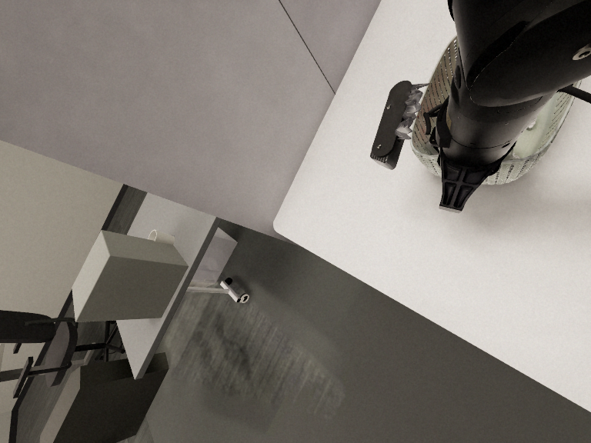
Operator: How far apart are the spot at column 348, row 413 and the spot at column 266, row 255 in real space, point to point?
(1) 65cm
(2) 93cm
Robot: 2
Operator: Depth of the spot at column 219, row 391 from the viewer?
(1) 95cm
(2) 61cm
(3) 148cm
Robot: 3
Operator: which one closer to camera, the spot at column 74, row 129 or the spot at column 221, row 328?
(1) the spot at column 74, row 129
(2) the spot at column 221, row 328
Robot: 1
